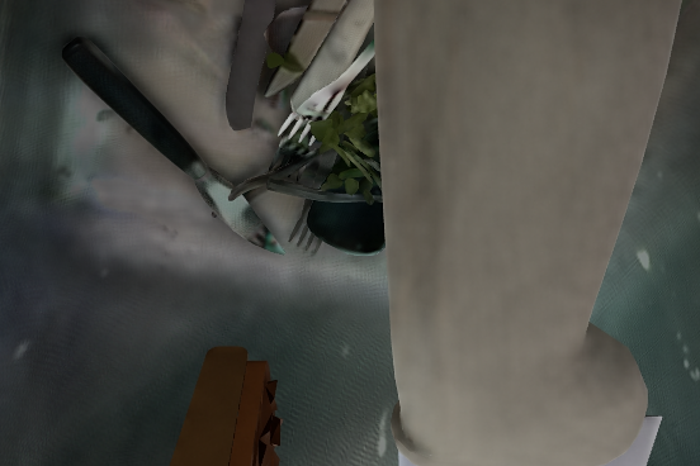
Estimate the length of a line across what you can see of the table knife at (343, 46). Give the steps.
Real size ≈ 1.8 cm
Opposite edges: (326, 36), (356, 54)
Size in the image = √((356 − 326)² + (54 − 36)²) = 35 px
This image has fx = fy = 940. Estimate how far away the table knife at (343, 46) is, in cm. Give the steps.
Depth = focal length × real size / size in the image = 940 × 1.8 / 35 = 48.3 cm
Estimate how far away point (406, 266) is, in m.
0.10
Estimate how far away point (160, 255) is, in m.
0.57
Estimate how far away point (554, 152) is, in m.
0.08
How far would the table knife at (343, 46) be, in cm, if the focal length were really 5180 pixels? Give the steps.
Depth = focal length × real size / size in the image = 5180 × 1.8 / 35 = 266.4 cm
